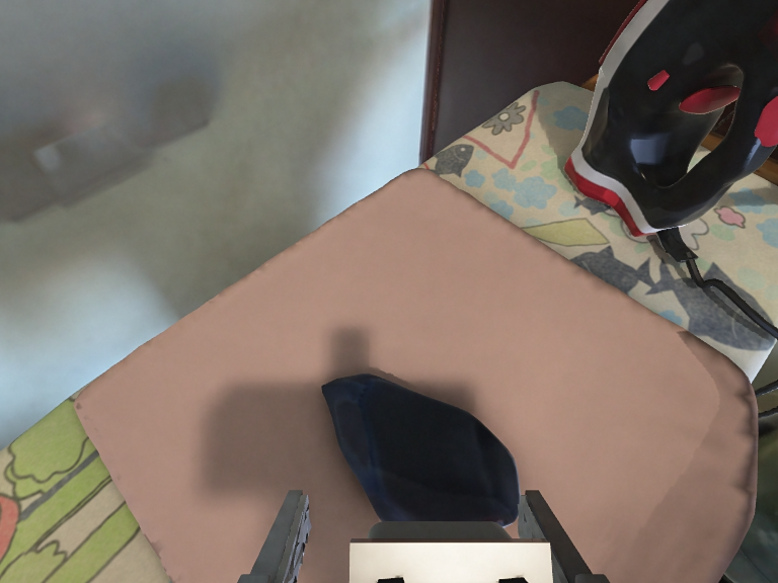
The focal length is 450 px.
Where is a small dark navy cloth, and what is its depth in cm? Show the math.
Location: (422, 472)
Endpoints: (338, 445), (511, 455)
Apparent span = sqrt((511 - 338)^2 + (455 - 445)^2) = 173 px
Actual span: about 10.9 cm
Depth = focal length * actual span / apparent span = 450 * 10.9 / 173 = 28.4 cm
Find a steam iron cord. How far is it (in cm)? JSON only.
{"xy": [746, 306], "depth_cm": 34.0}
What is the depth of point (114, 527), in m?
0.28
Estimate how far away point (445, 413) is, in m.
0.29
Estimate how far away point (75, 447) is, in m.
0.31
